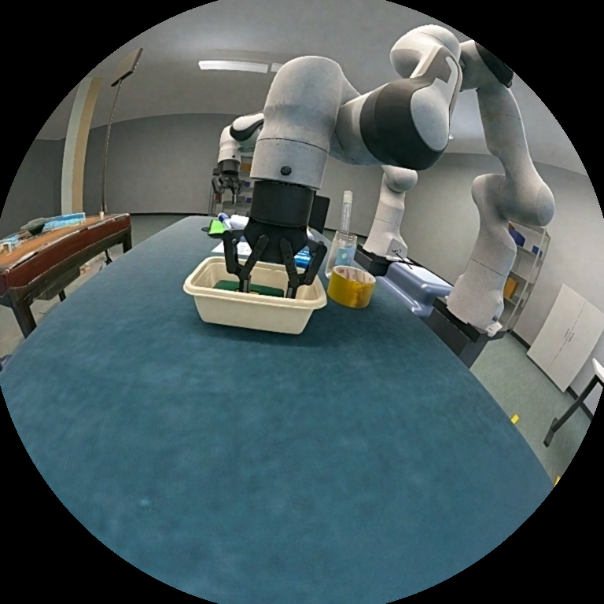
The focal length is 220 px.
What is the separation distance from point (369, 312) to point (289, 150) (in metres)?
0.31

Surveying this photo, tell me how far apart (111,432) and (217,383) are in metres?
0.12

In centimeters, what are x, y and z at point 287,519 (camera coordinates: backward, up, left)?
(-9.6, -15.2, 1.0)

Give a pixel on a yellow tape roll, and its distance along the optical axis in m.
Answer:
[348, 282], 0.384 m

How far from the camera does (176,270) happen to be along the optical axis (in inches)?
15.66

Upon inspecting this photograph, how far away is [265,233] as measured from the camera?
10.06 inches

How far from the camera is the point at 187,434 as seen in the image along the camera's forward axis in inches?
5.46

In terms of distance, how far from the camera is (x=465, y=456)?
5.64 inches

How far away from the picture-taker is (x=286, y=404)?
19.3cm

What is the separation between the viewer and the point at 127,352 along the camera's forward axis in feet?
0.62

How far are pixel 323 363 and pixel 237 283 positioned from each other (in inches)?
7.04

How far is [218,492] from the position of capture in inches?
4.09

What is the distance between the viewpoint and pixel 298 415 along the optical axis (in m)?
0.18

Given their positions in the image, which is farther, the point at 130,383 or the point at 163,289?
the point at 163,289

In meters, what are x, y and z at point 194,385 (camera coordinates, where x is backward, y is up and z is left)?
(-0.185, -0.083, 0.107)

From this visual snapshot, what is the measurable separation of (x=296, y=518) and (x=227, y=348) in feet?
0.64

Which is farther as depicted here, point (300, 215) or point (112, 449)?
point (300, 215)

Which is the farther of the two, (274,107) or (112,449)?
(274,107)
